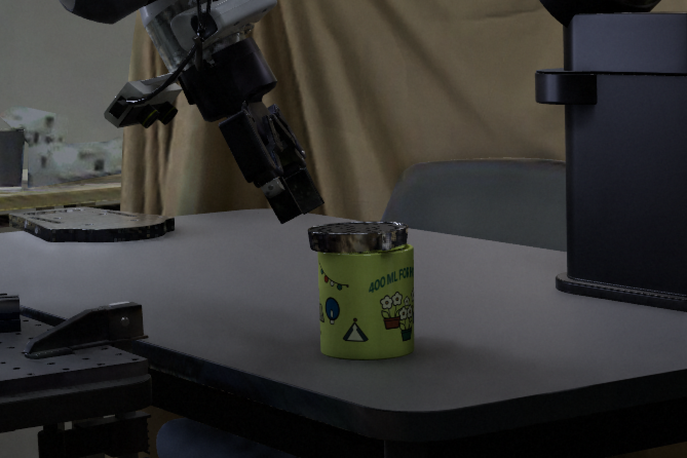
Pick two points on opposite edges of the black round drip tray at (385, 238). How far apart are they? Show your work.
Physical size: about 8.7 cm
Edges: (309, 237), (407, 237)
Size in pixels = 407 - 309 = 98 px
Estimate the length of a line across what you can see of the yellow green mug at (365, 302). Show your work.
Physical size: about 8.4 cm
Edges: (319, 304), (413, 301)
Size in pixels = sqrt((413 - 319)^2 + (304 - 301)^2) = 94 px
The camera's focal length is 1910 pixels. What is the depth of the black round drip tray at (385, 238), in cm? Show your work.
Depth = focal length * physical size / size in pixels = 1910 * 8.7 / 98 = 169.6 cm
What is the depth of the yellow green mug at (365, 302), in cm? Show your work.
Depth = focal length * physical size / size in pixels = 1910 * 8.4 / 94 = 170.7 cm
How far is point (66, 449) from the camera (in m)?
1.589
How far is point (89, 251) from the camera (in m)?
2.454
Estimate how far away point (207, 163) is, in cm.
286.8
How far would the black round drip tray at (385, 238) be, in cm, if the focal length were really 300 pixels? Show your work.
Depth = focal length * physical size / size in pixels = 300 * 8.7 / 98 = 26.6 cm
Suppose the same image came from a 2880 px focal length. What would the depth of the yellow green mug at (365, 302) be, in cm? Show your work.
Depth = focal length * physical size / size in pixels = 2880 * 8.4 / 94 = 257.4 cm
